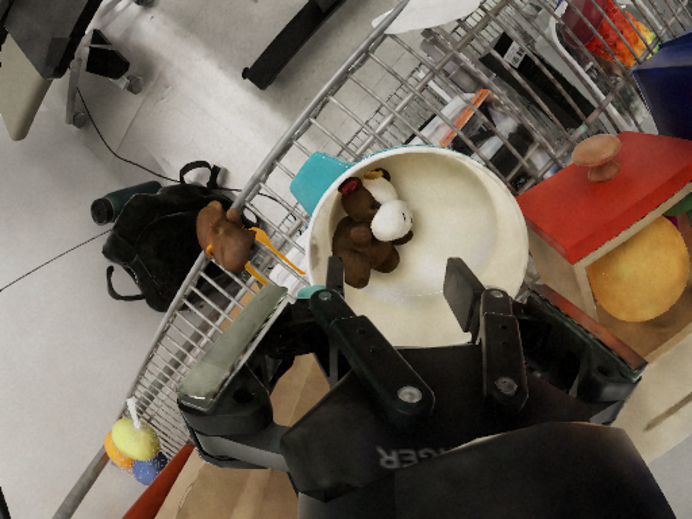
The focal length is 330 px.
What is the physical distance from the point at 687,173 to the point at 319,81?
0.912m

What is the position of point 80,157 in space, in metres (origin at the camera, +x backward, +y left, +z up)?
(-0.946, 1.006, 0.387)

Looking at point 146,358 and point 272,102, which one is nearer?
point 146,358

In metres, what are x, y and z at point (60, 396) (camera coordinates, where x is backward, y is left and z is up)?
(-0.450, 0.565, -0.271)

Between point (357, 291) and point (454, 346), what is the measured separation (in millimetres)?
145

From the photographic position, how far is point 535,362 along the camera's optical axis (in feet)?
0.382

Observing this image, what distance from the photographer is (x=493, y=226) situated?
0.215m

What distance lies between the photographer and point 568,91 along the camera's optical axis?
21.17 inches

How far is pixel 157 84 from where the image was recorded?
0.893 meters

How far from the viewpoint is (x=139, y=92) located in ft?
2.939

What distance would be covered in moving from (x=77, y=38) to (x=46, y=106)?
1.445 meters

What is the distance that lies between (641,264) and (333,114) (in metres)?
0.888

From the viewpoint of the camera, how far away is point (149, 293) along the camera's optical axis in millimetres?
727

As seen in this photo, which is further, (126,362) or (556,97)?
(126,362)

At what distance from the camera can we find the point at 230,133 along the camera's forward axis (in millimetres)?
937

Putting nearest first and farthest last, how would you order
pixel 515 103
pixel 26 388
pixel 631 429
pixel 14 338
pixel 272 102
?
1. pixel 631 429
2. pixel 26 388
3. pixel 14 338
4. pixel 515 103
5. pixel 272 102

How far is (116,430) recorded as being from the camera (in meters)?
0.353
